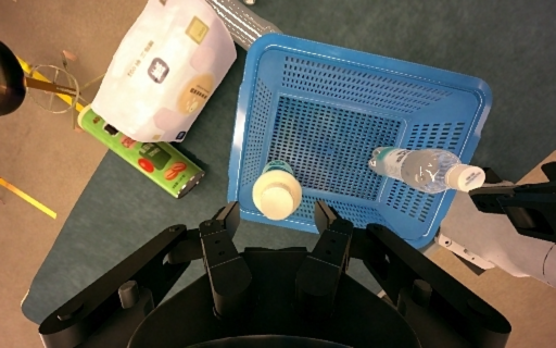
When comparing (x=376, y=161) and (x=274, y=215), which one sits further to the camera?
(x=376, y=161)

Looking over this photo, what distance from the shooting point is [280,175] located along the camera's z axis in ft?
0.662

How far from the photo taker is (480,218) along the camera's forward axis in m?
0.300

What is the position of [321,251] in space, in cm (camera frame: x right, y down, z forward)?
(1.9, 3.3, 7.0)

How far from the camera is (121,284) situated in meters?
0.060

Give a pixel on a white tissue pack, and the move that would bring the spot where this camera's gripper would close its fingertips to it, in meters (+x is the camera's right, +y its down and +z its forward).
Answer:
(158,108), offset (-0.165, -0.124, 0.078)

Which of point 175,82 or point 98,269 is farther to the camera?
point 98,269

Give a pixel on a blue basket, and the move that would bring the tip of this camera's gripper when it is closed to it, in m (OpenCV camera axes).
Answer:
[260,63], offset (-0.023, -0.183, 0.074)

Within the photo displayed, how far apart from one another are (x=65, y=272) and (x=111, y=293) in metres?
0.619

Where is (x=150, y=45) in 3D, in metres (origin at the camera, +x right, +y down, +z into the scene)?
(-0.160, -0.161, 0.206)

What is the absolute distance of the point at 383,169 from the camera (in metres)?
0.292

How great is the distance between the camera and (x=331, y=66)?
0.754ft

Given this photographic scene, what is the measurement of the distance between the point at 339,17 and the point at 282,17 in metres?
0.100

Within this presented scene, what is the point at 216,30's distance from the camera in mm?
219

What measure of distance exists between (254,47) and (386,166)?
0.274 meters

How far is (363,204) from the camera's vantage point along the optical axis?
1.167 feet

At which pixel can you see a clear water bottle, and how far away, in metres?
[436,164], 0.205 metres

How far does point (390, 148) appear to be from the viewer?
0.299 meters

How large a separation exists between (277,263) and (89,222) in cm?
53.6

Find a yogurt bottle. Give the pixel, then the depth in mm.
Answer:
(286,173), 205 mm

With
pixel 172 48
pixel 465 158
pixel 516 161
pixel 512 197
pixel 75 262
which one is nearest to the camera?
pixel 512 197
